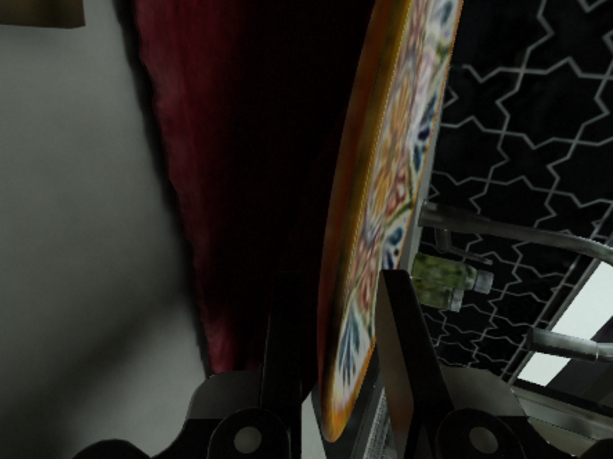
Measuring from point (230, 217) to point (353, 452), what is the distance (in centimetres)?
85.8

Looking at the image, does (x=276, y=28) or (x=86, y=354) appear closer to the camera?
(x=86, y=354)

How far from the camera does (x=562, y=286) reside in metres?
0.848

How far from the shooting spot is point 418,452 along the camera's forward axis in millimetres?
69

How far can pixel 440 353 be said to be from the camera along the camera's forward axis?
125.5 centimetres

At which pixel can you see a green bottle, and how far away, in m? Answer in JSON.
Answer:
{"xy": [426, 271], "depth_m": 0.861}

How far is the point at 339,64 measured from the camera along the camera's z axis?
0.470 feet

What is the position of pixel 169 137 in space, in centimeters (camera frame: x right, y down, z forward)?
(-2.5, -1.7, 7.0)

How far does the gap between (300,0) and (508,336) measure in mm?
1148

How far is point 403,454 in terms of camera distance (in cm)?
7.3

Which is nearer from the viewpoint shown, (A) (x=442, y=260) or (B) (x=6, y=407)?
(B) (x=6, y=407)

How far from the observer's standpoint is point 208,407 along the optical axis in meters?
0.067

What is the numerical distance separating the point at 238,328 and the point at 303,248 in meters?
0.039

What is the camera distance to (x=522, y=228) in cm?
69.1

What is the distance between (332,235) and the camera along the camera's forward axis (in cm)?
9.0

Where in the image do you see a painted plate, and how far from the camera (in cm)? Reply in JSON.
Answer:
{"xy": [364, 191], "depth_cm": 7.3}

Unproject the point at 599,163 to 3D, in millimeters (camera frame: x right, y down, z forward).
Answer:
(481, -108, 628)

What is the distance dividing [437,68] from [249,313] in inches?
9.32

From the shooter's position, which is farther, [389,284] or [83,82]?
[389,284]
